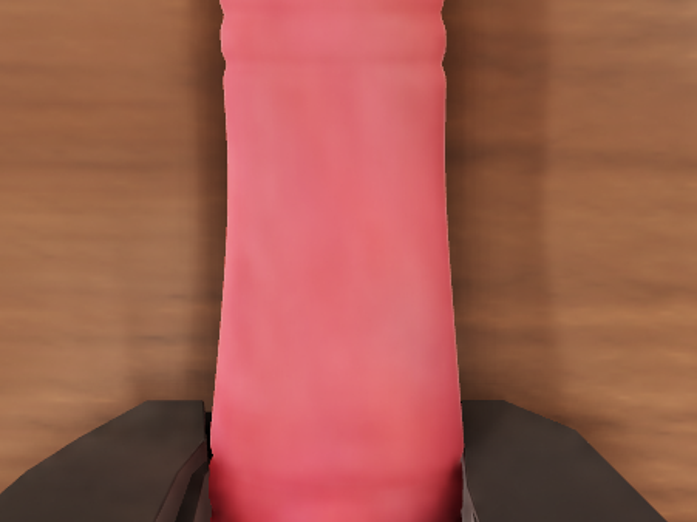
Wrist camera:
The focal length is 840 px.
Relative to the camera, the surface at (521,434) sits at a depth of 77 mm.
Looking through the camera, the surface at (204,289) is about 90 mm away.
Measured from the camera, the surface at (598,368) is 90 mm away.
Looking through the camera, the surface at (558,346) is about 89 mm away.
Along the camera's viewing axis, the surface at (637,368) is 89 mm out.
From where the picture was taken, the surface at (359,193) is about 70 mm away.
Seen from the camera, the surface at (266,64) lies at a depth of 69 mm.
